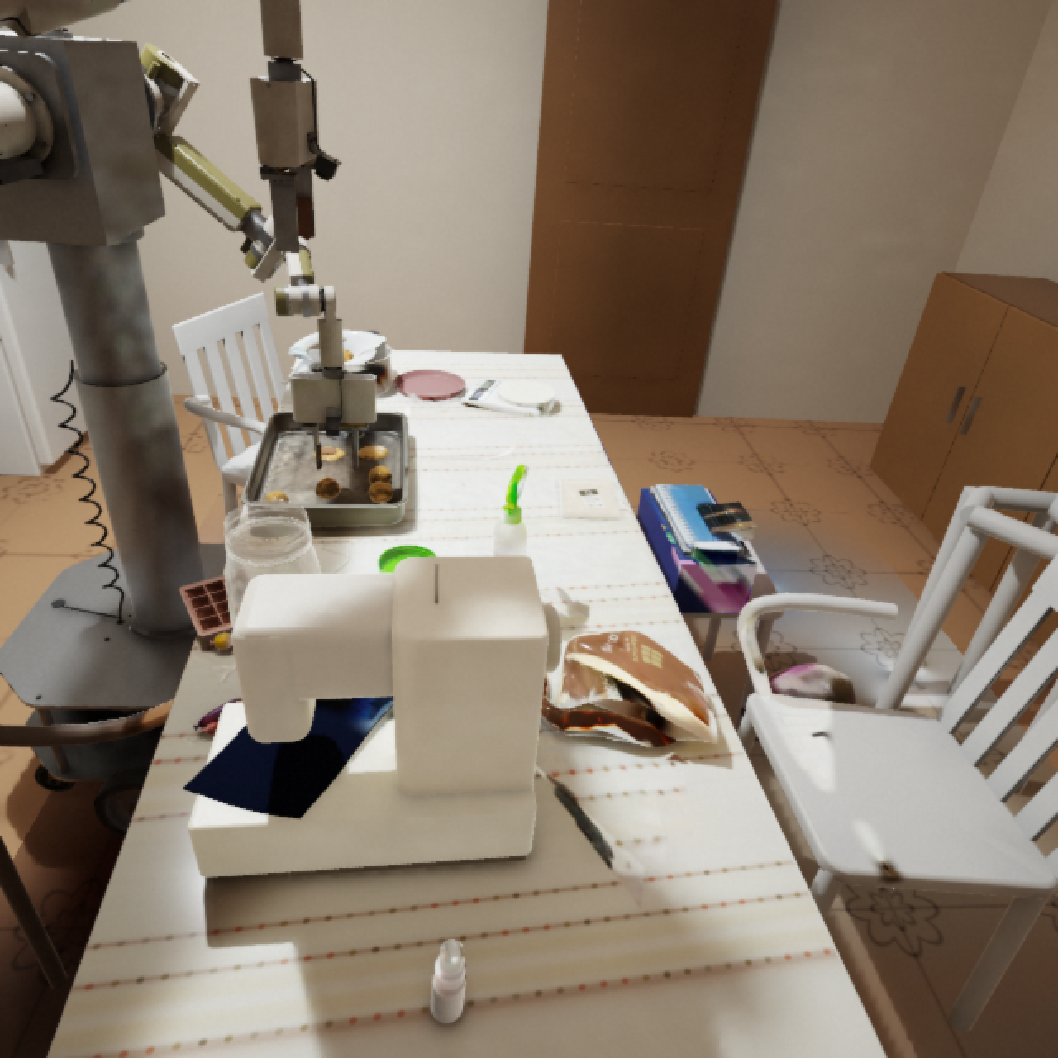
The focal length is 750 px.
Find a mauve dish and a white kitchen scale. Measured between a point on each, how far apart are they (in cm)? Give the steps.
Mauve dish: at (428, 387), depth ~ 194.7 cm
White kitchen scale: at (524, 402), depth ~ 182.8 cm
Difference across the image ~ 25.5 cm
Depth difference = 194.7 - 182.8 = 11.9 cm
Total distance = sqrt(difference across the image**2 + depth difference**2) = sqrt(25.5**2 + 11.9**2) = 28.1 cm
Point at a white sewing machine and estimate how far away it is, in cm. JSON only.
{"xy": [480, 681], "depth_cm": 71.3}
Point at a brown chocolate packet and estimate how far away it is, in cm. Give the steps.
Location: (630, 681)
Opposite edges: (562, 659), (707, 699)
Size in the image = sqrt((707 - 562)**2 + (699 - 659)**2) = 150 px
Real size ~ 20.0 cm
Depth = focal length * real size / size in the image = 750 * 20.0 / 150 = 100.0 cm
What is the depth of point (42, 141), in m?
1.038
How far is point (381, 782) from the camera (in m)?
0.793
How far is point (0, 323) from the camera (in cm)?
256.2
